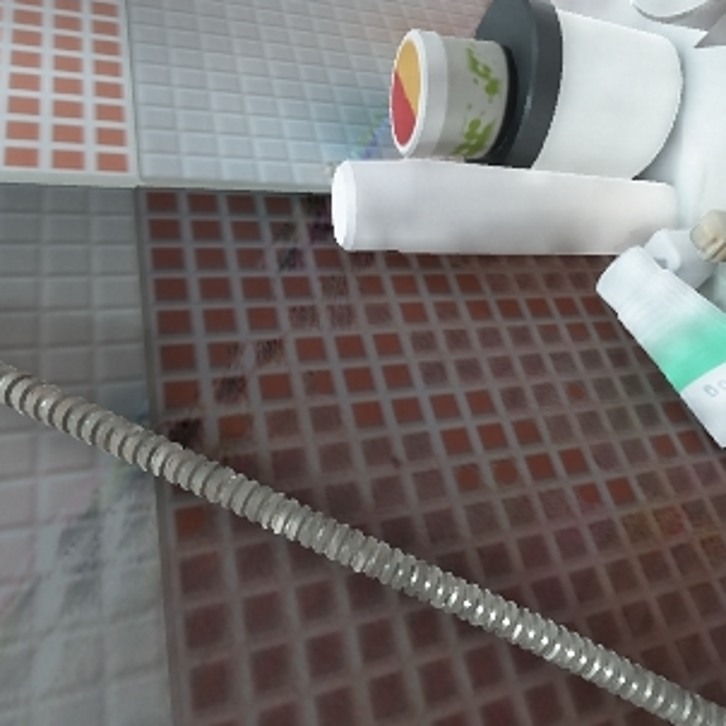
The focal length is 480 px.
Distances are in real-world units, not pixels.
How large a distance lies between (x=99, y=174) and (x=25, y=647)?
0.249 m

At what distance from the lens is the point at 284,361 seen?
0.257 metres

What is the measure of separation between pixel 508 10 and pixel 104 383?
292mm

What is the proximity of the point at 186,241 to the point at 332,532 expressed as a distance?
0.197 m

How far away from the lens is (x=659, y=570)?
0.688 feet

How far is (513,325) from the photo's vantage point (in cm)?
29.9

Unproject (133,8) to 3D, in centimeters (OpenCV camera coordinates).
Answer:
(-14.8, -22.2, 41.9)

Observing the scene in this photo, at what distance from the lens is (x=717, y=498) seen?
241 millimetres

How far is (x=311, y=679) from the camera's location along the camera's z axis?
16.4 cm

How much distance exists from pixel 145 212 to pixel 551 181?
8.97 inches

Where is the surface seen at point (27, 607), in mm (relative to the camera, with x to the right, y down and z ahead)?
(-121, 96, 173)

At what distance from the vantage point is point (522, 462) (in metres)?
0.239

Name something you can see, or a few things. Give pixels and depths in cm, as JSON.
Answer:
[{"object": "small pot", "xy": [443, 97], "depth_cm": 28.7}, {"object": "long white tube", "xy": [419, 217], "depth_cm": 27.0}, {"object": "small beige block", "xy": [719, 246], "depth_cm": 25.5}, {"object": "white jar", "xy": [597, 104], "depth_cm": 30.5}]

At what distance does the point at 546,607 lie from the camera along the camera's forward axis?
0.192 metres

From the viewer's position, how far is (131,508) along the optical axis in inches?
7.89
